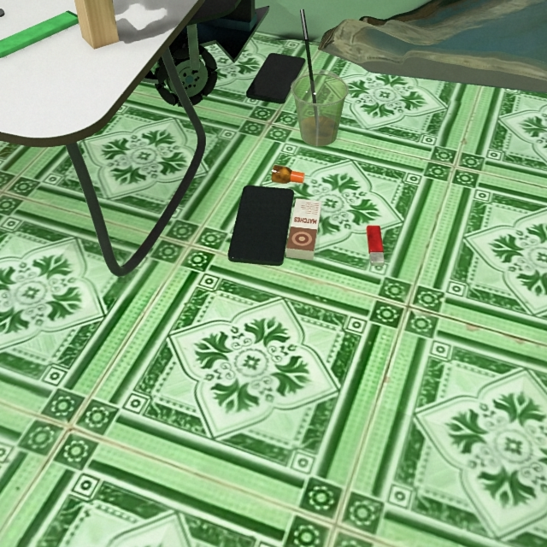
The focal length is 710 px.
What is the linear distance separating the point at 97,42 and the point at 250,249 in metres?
0.454

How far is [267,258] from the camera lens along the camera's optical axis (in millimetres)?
1325

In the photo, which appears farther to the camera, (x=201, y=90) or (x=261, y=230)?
(x=201, y=90)

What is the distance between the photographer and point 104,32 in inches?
45.22

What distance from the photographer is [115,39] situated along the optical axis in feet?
3.831

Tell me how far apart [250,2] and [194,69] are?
225mm

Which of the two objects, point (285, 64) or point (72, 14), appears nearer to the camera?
point (72, 14)

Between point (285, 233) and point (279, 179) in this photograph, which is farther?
point (279, 179)

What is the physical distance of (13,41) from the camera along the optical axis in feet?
3.773

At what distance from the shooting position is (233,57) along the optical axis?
1.562m

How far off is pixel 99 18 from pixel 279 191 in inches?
19.67

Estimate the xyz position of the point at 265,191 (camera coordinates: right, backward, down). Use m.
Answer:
(-0.017, -1.458, -0.170)

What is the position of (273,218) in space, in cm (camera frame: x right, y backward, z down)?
(-0.1, -140.1, -10.9)

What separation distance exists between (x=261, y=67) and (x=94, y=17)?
2.355 ft

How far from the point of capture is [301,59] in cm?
181.3

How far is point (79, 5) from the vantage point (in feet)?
3.693

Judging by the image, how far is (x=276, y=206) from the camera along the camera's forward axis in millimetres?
1425
